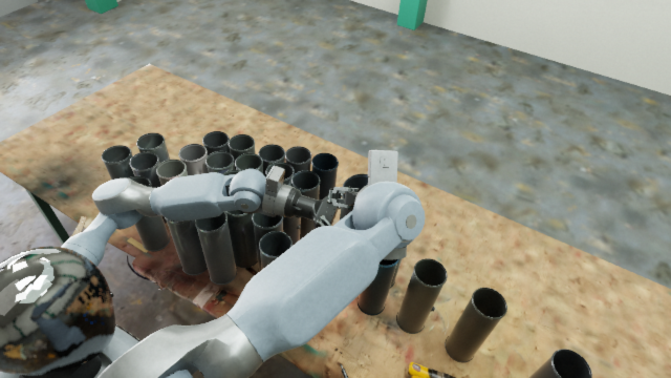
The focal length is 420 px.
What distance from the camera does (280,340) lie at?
46.0 cm

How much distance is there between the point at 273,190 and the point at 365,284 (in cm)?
47.0

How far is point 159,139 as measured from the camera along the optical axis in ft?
4.67

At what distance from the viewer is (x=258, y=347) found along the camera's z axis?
457 millimetres

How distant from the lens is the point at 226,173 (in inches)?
51.31

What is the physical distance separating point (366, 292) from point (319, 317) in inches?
29.94

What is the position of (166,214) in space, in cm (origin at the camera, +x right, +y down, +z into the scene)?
(-41.0, 6.2, 101.4)

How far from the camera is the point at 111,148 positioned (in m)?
1.35

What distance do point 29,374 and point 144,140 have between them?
95.7 centimetres

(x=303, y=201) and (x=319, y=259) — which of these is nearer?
(x=319, y=259)

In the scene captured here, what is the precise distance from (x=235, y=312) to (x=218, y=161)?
0.99 m

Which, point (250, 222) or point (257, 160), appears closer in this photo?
point (250, 222)

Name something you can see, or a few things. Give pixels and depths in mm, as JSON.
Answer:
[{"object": "grey cylinder", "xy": [431, 281], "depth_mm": 1187}]

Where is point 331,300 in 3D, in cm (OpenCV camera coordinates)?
(-0.4, 13.0, 48.9)

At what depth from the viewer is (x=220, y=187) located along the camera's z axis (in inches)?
39.47

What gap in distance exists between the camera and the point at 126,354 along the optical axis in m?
0.43

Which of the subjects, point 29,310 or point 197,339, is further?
point 29,310

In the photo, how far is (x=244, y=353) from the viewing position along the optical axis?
44.8 cm
